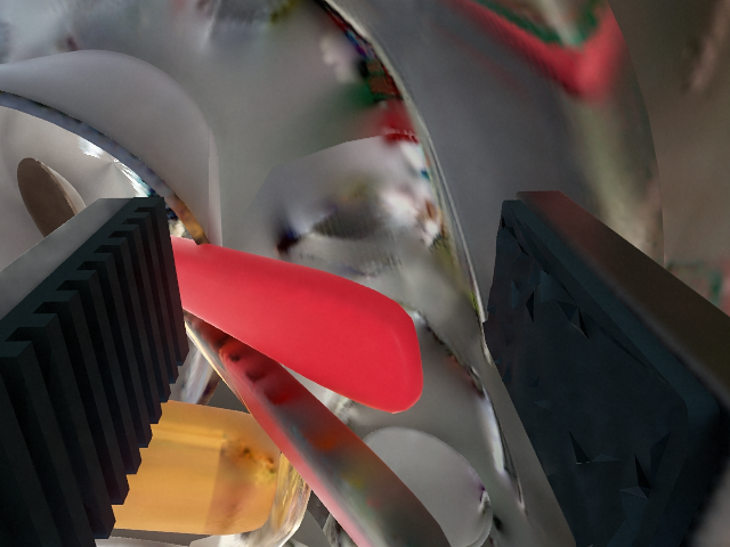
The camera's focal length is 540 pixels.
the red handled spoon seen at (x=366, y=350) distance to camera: 6.6 centimetres
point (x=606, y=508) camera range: 4.4 centimetres
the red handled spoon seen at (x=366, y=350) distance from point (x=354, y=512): 2.0 centimetres
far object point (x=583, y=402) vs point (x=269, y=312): point (x=269, y=312)
